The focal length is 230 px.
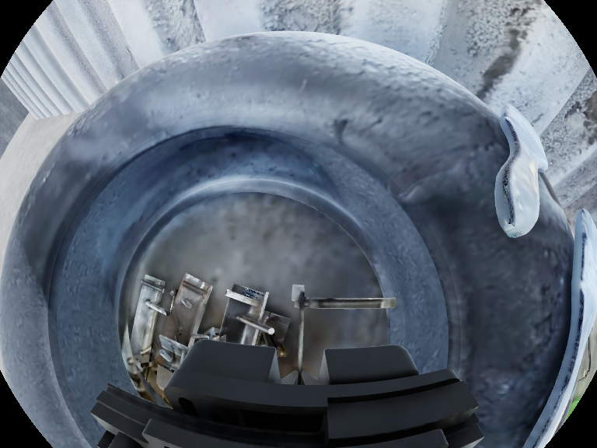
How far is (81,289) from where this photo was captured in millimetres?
277

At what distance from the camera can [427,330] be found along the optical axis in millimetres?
268

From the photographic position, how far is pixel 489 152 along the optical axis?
0.359 ft

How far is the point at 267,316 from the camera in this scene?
11.15 inches

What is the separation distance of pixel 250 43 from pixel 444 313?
41.7cm

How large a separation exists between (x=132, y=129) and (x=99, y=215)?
248 mm

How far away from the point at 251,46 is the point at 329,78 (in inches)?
3.55

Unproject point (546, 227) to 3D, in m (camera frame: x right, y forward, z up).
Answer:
(0.157, 0.084, -0.002)

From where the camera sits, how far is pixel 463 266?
0.119 meters

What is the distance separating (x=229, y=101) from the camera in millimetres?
188

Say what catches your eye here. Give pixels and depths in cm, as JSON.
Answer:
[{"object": "metal bracket", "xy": [144, 323], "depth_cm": 28.4}, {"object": "thin metal bar", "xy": [298, 288], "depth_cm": 15.2}]

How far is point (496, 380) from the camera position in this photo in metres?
0.079

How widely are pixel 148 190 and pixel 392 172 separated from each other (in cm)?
42.2

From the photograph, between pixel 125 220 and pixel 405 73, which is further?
pixel 125 220

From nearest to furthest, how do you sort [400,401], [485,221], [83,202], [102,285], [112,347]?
[400,401], [485,221], [83,202], [112,347], [102,285]

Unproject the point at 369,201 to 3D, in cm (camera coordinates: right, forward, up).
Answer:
(11.2, 34.9, 3.6)

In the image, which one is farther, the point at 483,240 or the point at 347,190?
the point at 347,190

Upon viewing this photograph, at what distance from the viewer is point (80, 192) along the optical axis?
0.172m
